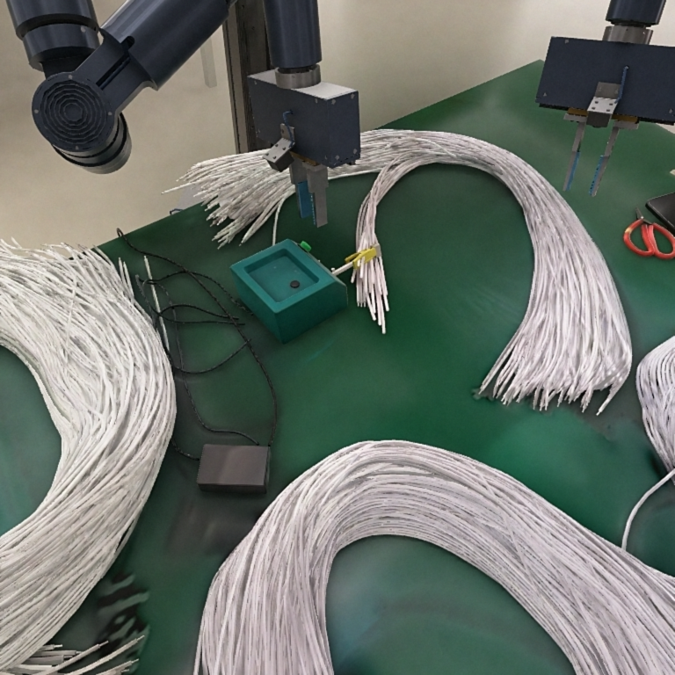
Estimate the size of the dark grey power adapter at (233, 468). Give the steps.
Real size ~ 7.3 cm
Opposite edges: (199, 467), (269, 470)
Size in the image = sqrt((269 - 199)**2 + (470 - 467)**2) = 70 px
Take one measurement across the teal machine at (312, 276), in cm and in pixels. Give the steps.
Real size ~ 11.4 cm
Opposite edges: (291, 240), (335, 314)
Size in the image = sqrt((335 - 291)**2 + (314 - 240)**2) = 86 px
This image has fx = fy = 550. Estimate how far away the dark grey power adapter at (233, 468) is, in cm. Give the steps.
Distance = focal length * real size / size in the image = 550 * 7.3 / 70 = 57.4 cm
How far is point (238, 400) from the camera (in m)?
0.65
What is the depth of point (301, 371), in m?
0.68
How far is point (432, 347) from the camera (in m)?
0.71
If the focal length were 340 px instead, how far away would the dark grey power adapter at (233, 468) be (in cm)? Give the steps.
Distance = focal length * real size / size in the image = 340 * 7.3 / 70 = 35.5 cm
